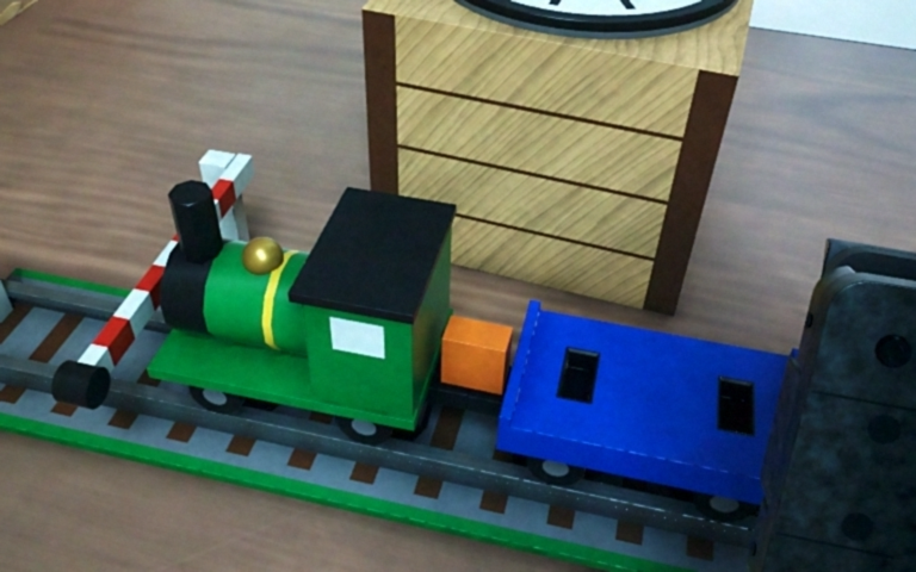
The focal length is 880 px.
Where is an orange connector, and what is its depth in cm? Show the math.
Position in the image: (487, 354)
Opposite edges: (441, 347), (509, 361)
Apparent size = sqrt((509 - 441)**2 + (361 - 347)**2) = 69 px
Actual size ~ 2.3 cm
Depth = focal length * actual size / apparent size = 880 * 2.3 / 69 = 29.3 cm
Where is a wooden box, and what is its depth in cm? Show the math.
Position in the image: (579, 161)
Opposite edges: (368, 158), (716, 158)
Apparent size = 716 - 368 = 348 px
Actual size ~ 14.7 cm
Depth = focal length * actual size / apparent size = 880 * 14.7 / 348 = 37.2 cm
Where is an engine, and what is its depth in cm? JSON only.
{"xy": [272, 319], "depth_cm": 29.0}
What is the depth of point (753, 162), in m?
0.483
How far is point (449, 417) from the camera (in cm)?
33.8
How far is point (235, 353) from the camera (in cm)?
31.0
